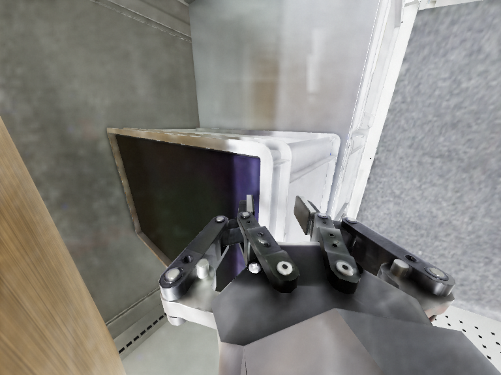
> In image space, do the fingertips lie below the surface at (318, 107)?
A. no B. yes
B. yes
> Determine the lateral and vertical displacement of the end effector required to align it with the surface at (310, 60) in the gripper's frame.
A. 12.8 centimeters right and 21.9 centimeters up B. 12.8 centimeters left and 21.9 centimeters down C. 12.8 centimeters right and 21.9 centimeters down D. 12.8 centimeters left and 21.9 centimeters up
A. 12.8 centimeters right and 21.9 centimeters up
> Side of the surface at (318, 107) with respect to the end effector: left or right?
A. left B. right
B. right
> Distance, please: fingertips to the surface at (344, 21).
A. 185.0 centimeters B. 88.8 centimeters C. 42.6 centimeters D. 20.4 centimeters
C. 42.6 centimeters
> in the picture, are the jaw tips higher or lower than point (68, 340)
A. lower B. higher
B. higher
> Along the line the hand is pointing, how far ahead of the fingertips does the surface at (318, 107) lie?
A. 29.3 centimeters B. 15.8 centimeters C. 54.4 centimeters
A. 29.3 centimeters
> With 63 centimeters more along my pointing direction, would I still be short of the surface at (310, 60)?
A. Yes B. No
B. No
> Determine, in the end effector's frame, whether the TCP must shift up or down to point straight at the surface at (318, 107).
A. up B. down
A. up
